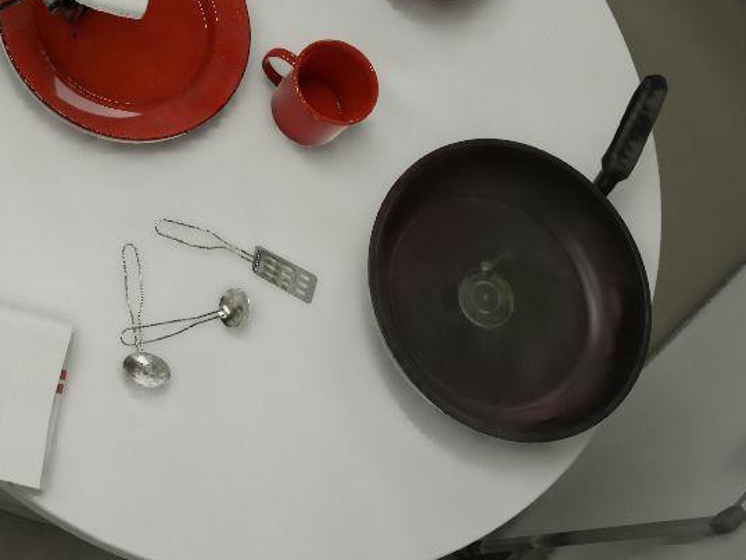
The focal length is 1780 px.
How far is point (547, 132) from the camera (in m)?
1.921
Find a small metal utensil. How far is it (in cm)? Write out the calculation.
Position in the image: (262, 251)
Edges: (164, 219), (314, 289)
Apparent span = √((314 − 164)² + (289 − 219)²) = 166 px
Physical span ≈ 16.6 cm
Distance from the camera = focal length × physical span / apparent span = 1780 × 16.6 / 166 = 178.0 cm
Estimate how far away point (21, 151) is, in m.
1.712
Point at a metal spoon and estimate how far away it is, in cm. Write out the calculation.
Position in the image: (142, 379)
Edges: (123, 369), (170, 369)
Apparent span = 170 − 123 = 47 px
Physical span ≈ 4.6 cm
Distance from the camera = focal length × physical span / apparent span = 1780 × 4.6 / 47 = 174.2 cm
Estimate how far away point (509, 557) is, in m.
2.553
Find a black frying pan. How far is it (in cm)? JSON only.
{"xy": [498, 262], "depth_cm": 184.2}
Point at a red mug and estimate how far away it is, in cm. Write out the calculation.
Position in the image: (307, 117)
Edges: (270, 102), (377, 80)
Apparent span = √((377 − 270)² + (102 − 80)²) = 109 px
Physical span ≈ 11.2 cm
Distance from the camera = focal length × physical span / apparent span = 1780 × 11.2 / 109 = 182.9 cm
